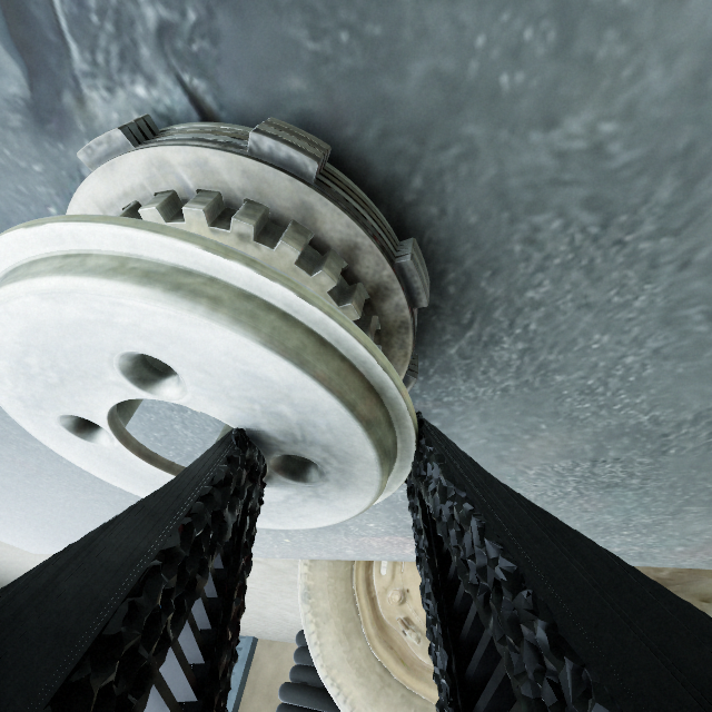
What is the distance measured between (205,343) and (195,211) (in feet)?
0.129

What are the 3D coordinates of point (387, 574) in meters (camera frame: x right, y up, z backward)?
(0.043, -0.294, -0.506)

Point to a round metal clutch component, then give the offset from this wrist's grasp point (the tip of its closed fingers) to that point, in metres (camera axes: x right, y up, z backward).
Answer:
(110, 186), offset (-0.055, 0.063, 0.008)

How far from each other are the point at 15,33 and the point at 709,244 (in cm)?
17.8

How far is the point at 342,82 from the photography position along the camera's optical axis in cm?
8.5

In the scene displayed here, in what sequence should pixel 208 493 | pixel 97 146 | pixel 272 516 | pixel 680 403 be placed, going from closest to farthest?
pixel 208 493 < pixel 97 146 < pixel 272 516 < pixel 680 403

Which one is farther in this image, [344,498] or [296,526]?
[296,526]

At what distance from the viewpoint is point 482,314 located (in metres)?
0.124

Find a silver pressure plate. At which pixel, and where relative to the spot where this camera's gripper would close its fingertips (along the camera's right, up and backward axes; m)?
(61, 317), offset (-0.045, 0.027, 0.037)

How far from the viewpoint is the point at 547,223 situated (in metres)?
0.100

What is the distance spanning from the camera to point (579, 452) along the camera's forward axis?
0.551 feet

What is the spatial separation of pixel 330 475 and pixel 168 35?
10.7 centimetres

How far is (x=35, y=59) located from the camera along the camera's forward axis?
0.092m

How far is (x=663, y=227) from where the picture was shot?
0.096m

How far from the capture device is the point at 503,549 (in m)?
0.049

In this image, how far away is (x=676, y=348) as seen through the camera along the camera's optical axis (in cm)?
12.1

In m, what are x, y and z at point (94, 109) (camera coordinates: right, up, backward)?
(-0.068, 0.064, -0.098)

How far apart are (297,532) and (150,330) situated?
0.933 feet

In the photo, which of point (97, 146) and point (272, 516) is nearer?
point (97, 146)
